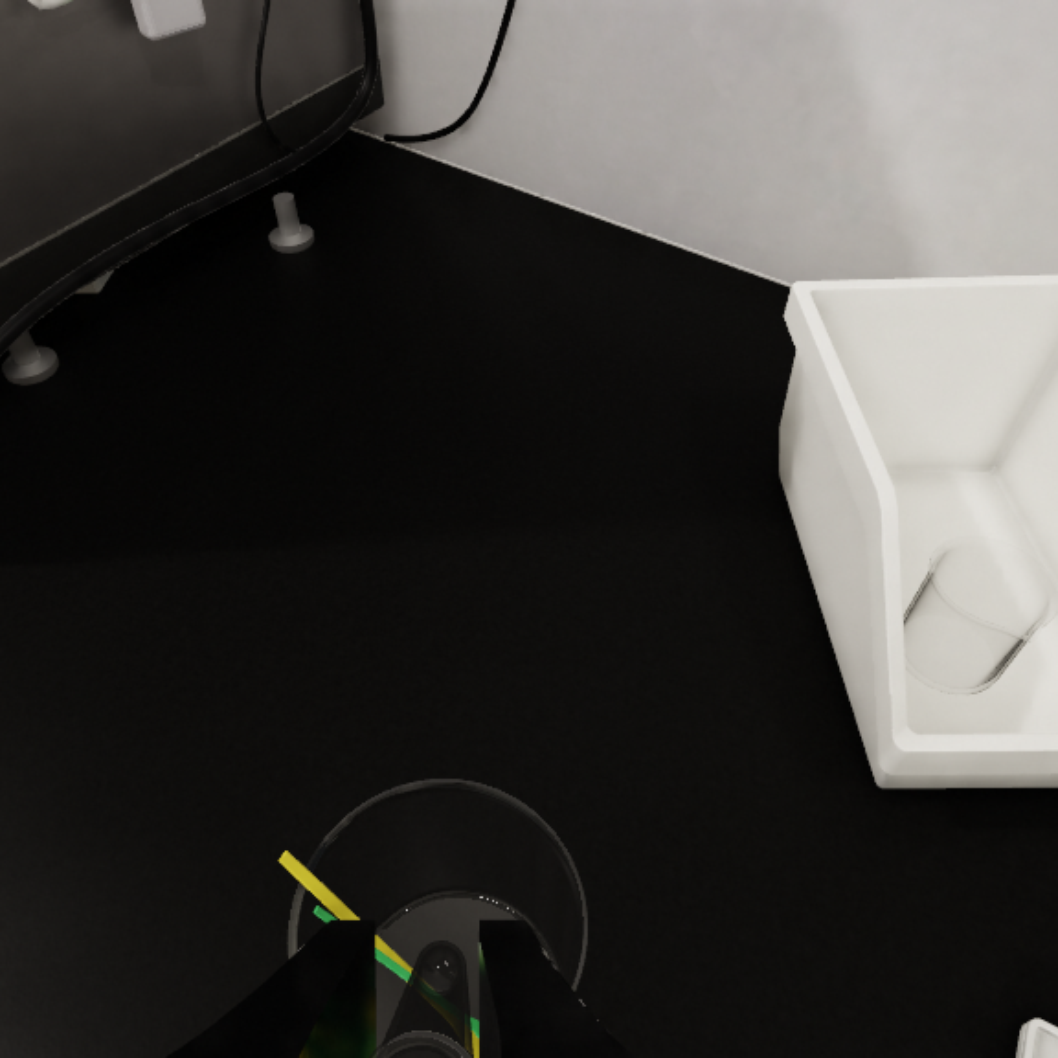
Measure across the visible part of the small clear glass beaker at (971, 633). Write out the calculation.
Actual size ~ 7.1 cm
Opposite edges: (944, 692), (1012, 545)
Size in the image = sqrt((1012 - 944)**2 + (692 - 545)**2) = 162 px
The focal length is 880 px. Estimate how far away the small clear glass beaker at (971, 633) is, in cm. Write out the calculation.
Depth = focal length * actual size / size in the image = 880 * 7.1 / 162 = 38.6 cm
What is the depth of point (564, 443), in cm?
52.7
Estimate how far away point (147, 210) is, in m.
0.61
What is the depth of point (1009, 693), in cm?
39.9
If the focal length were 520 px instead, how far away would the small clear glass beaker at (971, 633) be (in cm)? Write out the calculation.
Depth = focal length * actual size / size in the image = 520 * 7.1 / 162 = 22.8 cm
